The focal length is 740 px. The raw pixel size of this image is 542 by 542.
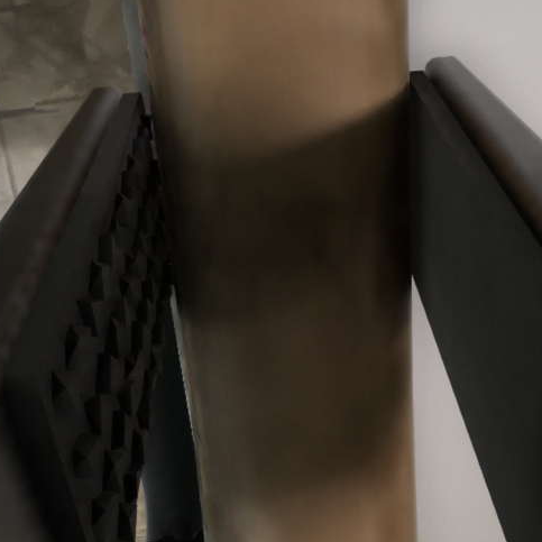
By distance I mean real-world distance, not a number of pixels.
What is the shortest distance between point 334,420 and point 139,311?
2.9 cm

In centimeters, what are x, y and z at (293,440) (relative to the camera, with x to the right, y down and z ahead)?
(0.3, 2.0, 8.8)

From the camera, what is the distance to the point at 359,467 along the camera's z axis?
9.0 centimetres

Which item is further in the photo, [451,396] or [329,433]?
[451,396]

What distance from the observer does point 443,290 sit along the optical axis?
7.3 centimetres

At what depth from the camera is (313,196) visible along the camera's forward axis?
0.08 meters

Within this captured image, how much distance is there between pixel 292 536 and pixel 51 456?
0.178ft

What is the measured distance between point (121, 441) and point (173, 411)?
0.79 m

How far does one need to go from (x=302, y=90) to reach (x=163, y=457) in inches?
30.77

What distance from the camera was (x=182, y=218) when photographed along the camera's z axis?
8.0 centimetres

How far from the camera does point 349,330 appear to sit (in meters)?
0.08

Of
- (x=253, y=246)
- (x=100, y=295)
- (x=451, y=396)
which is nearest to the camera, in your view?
(x=100, y=295)

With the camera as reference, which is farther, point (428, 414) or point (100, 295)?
point (428, 414)

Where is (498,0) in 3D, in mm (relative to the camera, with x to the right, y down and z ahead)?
(32, -38, 103)

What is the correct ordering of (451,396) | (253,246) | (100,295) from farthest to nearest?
(451,396)
(253,246)
(100,295)

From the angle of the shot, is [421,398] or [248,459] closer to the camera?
[248,459]

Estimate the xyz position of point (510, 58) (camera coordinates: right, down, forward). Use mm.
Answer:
(35, -31, 106)

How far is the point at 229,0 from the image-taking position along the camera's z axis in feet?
0.23

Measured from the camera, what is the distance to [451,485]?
0.13 meters

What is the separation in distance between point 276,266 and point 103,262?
0.083 ft

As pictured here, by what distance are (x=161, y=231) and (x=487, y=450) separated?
1.70 inches

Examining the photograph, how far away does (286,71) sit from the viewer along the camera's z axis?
7.3 cm

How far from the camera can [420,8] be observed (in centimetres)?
10.3
